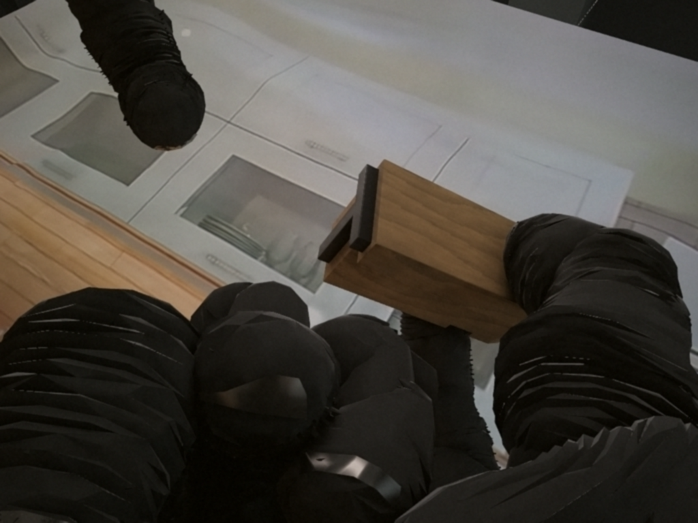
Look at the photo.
**Question:** Can you tell if the point at (431, 398) is closer to the camera than the point at (457, 314)?
**Answer:** yes

**Question:** Can you tell if the point at (431, 278) is closer to the camera than the point at (322, 454)?
**Answer:** no

**Question:** Can you tell if the point at (510, 278) is closer to the camera than the point at (204, 311)?
**Answer:** no

